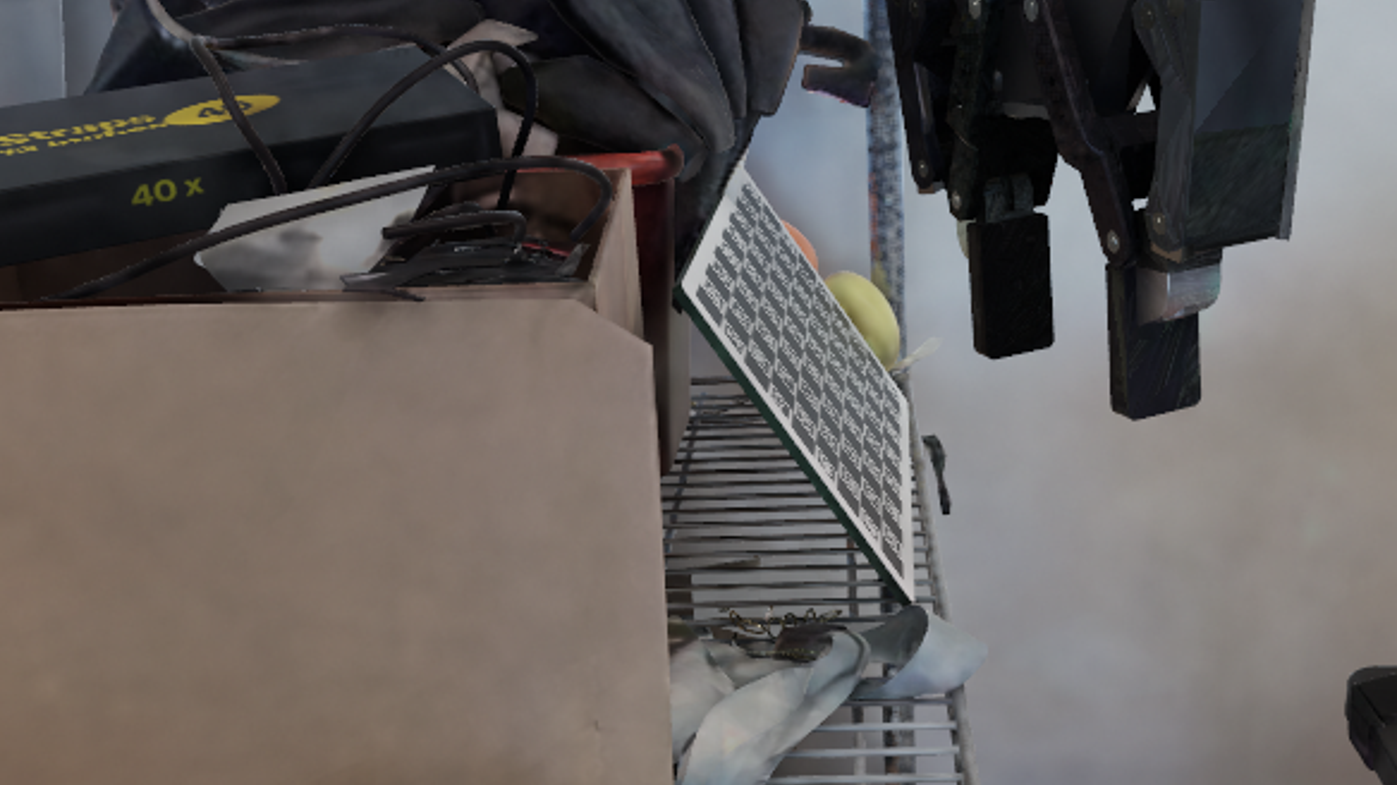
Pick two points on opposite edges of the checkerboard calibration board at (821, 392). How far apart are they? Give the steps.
Actual size ≈ 20.2 cm
Endpoints: (704, 225), (911, 520)
Apparent size = √((911 - 704)² + (520 - 225)²) = 360 px
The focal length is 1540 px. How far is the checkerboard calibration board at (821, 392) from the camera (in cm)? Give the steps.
Distance from the camera = focal length · actual size / apparent size = 1540 · 20.2 / 360 = 86.4 cm
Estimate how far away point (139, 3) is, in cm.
84.9
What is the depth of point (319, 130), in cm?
64.0
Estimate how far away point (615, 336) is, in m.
0.58
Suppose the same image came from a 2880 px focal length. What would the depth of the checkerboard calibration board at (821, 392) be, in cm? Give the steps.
Distance from the camera = focal length · actual size / apparent size = 2880 · 20.2 / 360 = 161.6 cm
